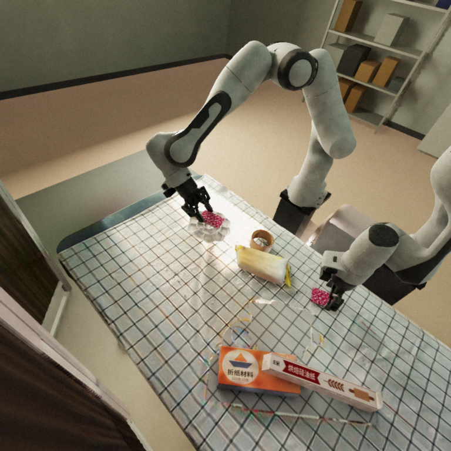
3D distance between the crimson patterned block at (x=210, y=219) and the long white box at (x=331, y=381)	64 cm
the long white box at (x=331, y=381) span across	5 cm
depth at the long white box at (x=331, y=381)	65 cm
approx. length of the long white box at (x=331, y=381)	33 cm
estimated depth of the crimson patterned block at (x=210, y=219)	100 cm
